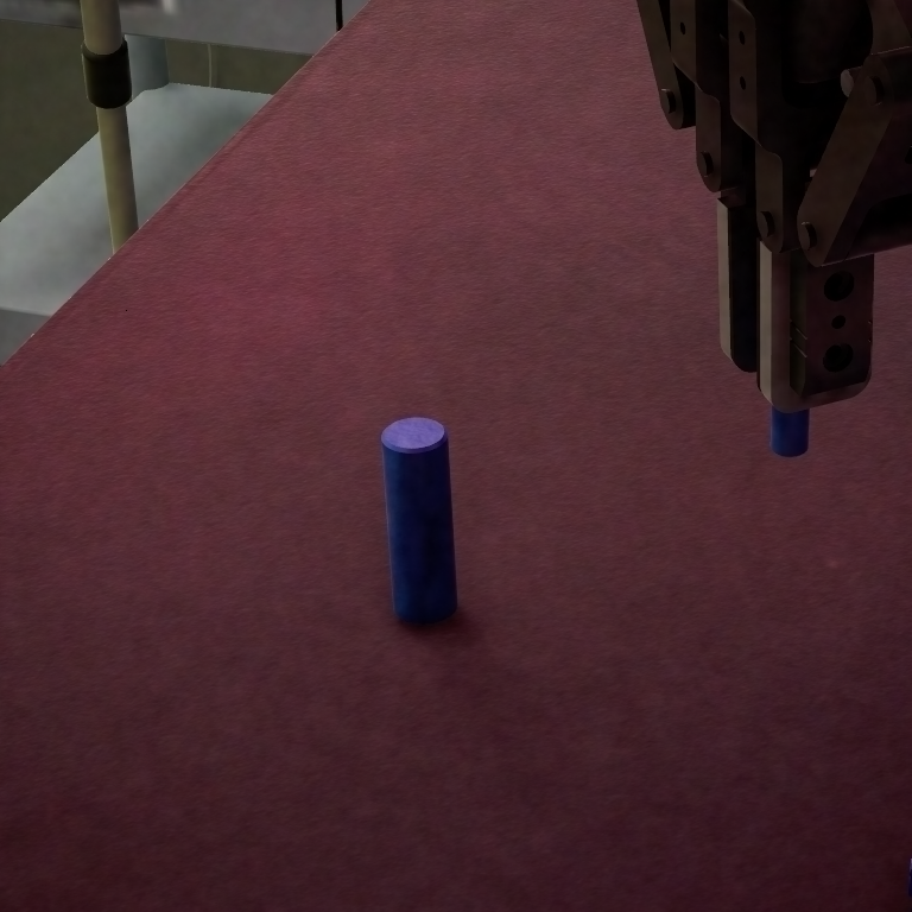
Query: gripper aperture needed for the blue cylinder near (417,546)? Report lengths in cm.
Result: ~1.5 centimeters
Query: Depth to the blue cylinder near (417,546), please. Report lengths in cm.
Result: ~69.1 centimeters
Query: Length of the blue cylinder near (417,546) (longest side)? Report lengths in cm.
Result: ~5.1 centimeters
